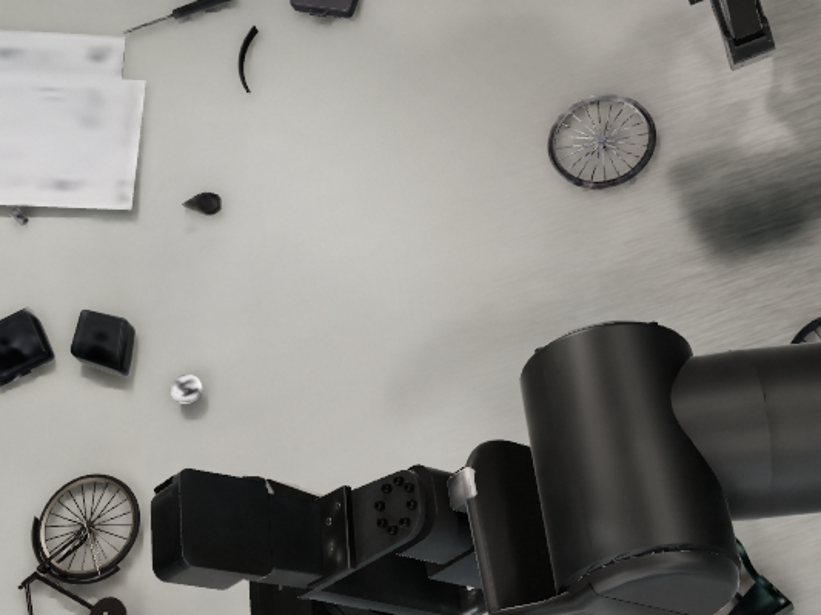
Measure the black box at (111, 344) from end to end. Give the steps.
Real size ~ 3.9 cm
Opposite edges: (73, 335), (133, 350)
Size in the image = sqrt((133 - 73)**2 + (350 - 335)**2) = 62 px
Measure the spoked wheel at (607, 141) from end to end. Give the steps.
Real size ~ 6.8 cm
Opposite edges: (547, 141), (655, 141)
Size in the image = 655 - 547 = 108 px
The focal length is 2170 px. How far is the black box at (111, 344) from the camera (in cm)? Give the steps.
Distance = focal length * real size / size in the image = 2170 * 3.9 / 62 = 136.5 cm
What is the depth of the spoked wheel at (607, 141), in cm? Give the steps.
Distance = focal length * real size / size in the image = 2170 * 6.8 / 108 = 136.6 cm
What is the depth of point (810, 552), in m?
1.210
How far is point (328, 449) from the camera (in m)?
1.303
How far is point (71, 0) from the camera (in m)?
1.480
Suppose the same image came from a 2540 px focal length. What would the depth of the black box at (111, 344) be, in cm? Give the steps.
Distance = focal length * real size / size in the image = 2540 * 3.9 / 62 = 159.8 cm
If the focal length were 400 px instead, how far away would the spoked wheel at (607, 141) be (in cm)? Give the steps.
Distance = focal length * real size / size in the image = 400 * 6.8 / 108 = 25.2 cm
